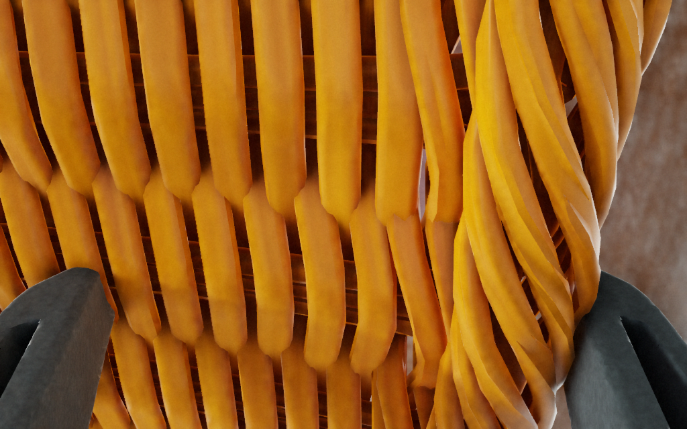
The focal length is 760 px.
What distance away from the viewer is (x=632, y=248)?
0.103m

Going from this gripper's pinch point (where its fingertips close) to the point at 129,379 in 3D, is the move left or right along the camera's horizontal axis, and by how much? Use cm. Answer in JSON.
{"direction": "left", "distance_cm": 2.6}

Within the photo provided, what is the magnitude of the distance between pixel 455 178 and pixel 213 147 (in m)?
0.024

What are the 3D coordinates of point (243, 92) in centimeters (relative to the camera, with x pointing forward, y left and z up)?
(7.0, 0.9, 1.1)

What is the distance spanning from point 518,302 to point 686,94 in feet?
0.122

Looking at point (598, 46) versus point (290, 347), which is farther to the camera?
point (290, 347)

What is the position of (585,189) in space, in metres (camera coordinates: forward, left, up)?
(0.064, -0.020, 0.002)

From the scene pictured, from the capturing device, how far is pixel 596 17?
2.15 inches

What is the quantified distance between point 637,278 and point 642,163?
16 mm

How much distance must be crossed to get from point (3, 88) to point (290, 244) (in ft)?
0.108

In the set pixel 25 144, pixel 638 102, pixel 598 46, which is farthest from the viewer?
pixel 638 102

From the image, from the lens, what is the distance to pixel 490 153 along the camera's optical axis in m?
0.063

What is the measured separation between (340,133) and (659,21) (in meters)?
0.028

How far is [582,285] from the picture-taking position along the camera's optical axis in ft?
0.238

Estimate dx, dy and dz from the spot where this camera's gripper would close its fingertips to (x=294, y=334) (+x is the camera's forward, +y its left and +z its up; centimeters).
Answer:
(0.4, 0.4, -0.4)

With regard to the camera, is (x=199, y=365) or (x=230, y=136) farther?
(x=199, y=365)

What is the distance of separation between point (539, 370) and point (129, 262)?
0.148 ft

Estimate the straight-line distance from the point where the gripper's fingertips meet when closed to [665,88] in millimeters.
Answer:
48

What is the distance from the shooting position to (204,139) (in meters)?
0.077

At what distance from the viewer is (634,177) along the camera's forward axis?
0.329 ft

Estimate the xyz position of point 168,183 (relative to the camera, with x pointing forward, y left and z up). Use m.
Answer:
(0.079, 0.018, 0.003)

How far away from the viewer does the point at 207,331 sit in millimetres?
93

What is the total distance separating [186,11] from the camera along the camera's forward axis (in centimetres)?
6.9

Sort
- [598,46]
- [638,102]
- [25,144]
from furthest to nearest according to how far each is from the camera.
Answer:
[638,102] → [25,144] → [598,46]

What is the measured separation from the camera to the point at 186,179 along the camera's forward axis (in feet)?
0.258
